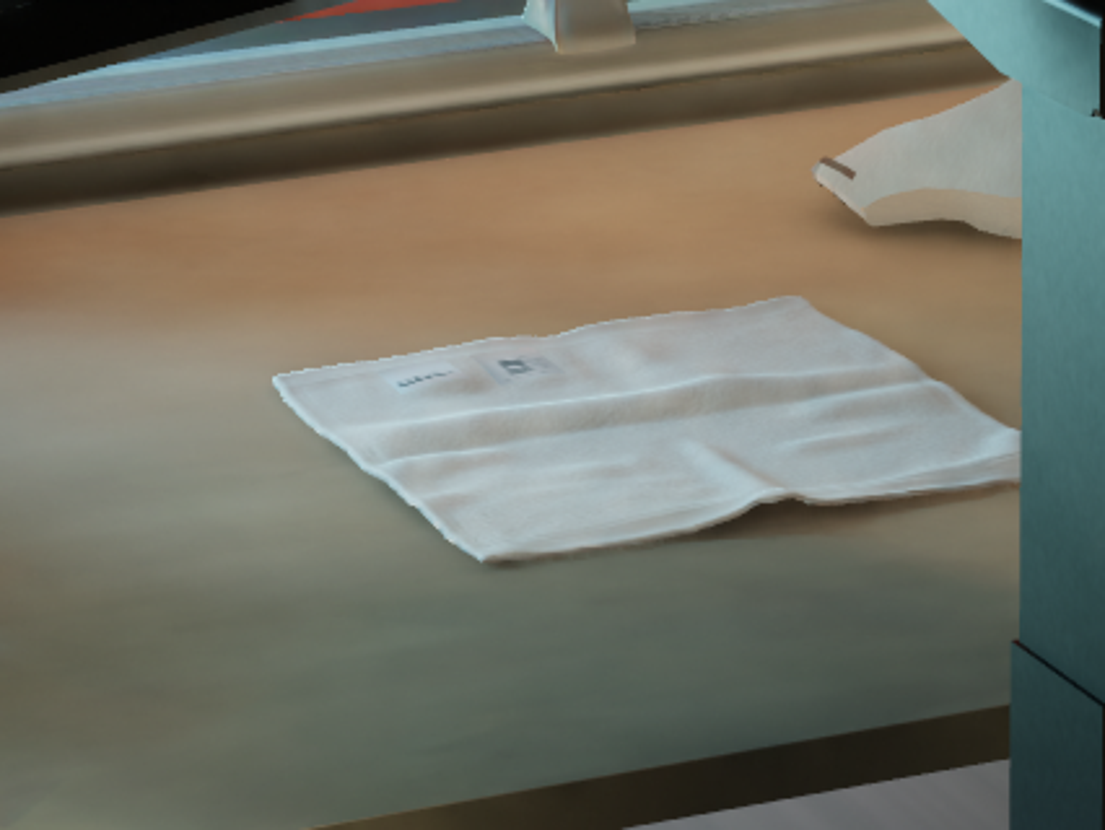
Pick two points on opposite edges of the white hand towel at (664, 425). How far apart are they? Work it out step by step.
Real size: about 30.5 cm
Edges: (363, 471), (946, 383)
Size in pixels = sqrt((946 - 363)^2 + (471 - 383)^2) = 590 px
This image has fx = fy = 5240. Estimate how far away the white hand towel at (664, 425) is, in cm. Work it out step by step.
Depth = focal length * real size / size in pixels = 5240 * 30.5 / 590 = 270.9 cm
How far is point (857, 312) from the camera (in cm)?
276.5
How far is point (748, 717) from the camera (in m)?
2.231
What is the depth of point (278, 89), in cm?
304.7
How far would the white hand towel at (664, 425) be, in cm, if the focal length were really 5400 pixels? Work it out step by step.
Depth = focal length * real size / size in pixels = 5400 * 30.5 / 590 = 279.2 cm
